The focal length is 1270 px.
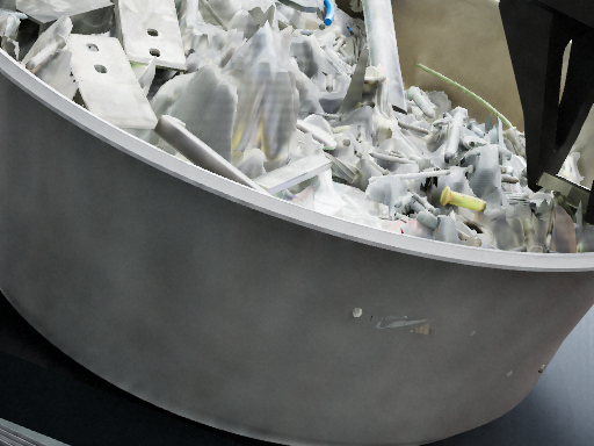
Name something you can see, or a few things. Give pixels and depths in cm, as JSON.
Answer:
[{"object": "large round bowl", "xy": [151, 229], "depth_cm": 35.0}]

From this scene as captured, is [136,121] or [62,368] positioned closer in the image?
[136,121]

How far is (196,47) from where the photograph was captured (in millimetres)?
438

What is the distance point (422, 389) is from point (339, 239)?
74 millimetres

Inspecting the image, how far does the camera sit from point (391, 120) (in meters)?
0.44

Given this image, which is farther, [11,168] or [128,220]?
[11,168]

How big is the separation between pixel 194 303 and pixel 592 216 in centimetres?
14.1

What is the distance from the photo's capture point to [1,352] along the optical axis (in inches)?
15.72

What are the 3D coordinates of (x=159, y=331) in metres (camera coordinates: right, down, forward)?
(-0.040, 0.032, 0.370)

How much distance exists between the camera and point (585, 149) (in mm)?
509

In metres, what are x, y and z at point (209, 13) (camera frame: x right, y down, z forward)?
(-0.032, -0.076, 0.457)

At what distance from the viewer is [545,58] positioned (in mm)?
386

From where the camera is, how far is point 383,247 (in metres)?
0.33

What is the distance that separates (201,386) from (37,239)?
2.60 inches

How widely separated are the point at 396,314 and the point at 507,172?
11.1 centimetres

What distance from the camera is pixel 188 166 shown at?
32.3cm

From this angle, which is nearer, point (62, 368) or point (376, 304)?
point (376, 304)

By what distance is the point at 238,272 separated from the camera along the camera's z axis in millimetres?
349
